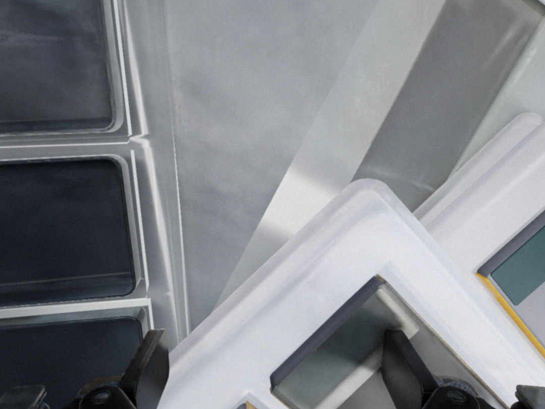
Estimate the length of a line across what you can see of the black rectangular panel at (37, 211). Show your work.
Actual size ≈ 7.0 cm
Edge pixels: (35, 158), (42, 303)
Apparent size = √((42 − 35)² + (303 − 158)²) = 145 px
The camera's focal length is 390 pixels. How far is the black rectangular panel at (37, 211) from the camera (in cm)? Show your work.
Depth = focal length × actual size ÷ apparent size = 390 × 7.0 ÷ 145 = 18.8 cm
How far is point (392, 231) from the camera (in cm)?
14.9
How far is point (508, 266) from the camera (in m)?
0.20
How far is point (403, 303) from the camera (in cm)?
15.3
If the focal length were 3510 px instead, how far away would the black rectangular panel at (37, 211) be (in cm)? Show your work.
Depth = focal length × actual size ÷ apparent size = 3510 × 7.0 ÷ 145 = 169.4 cm
